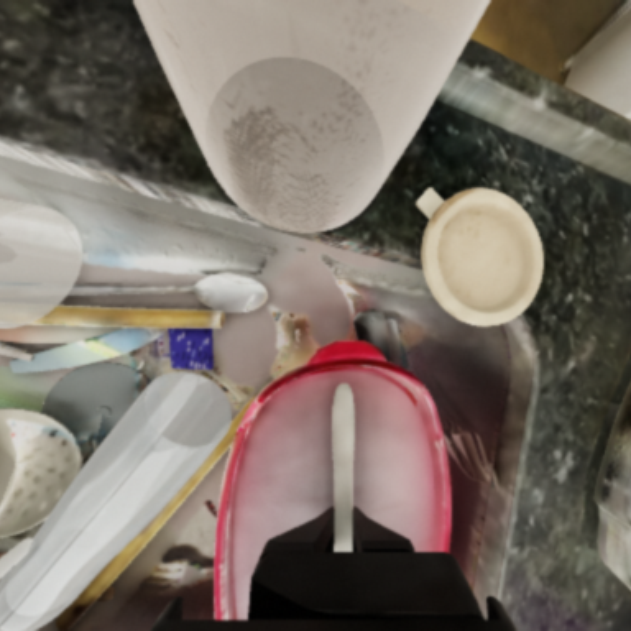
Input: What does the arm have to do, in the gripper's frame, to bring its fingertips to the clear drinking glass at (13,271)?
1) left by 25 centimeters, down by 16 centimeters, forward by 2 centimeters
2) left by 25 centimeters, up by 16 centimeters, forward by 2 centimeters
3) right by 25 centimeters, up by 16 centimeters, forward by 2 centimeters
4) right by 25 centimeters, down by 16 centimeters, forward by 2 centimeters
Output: 2
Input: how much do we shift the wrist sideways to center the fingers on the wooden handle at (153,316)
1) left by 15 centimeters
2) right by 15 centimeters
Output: 1
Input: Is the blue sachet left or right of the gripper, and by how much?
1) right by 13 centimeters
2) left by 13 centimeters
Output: 2
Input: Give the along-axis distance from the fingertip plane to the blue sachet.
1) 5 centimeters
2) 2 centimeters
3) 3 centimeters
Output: 1
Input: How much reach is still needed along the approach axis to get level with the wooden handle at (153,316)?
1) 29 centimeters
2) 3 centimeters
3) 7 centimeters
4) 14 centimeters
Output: 2
